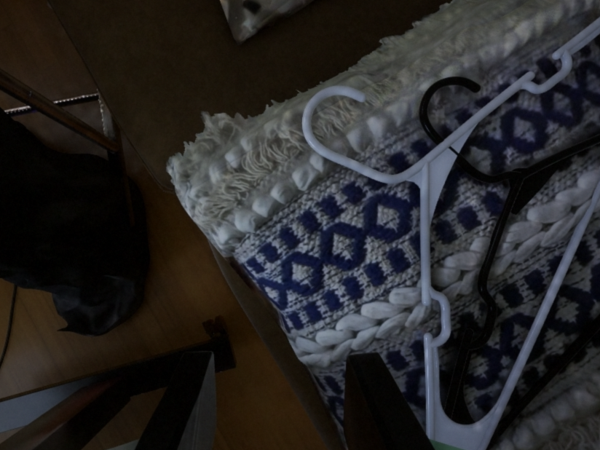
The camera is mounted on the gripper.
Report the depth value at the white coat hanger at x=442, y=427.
Approximately 0.266 m.
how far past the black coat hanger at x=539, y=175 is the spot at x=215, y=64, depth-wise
Approximately 0.146 m.
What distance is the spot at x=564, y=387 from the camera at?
Approximately 0.289 m.
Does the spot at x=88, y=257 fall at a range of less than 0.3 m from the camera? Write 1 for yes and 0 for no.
0
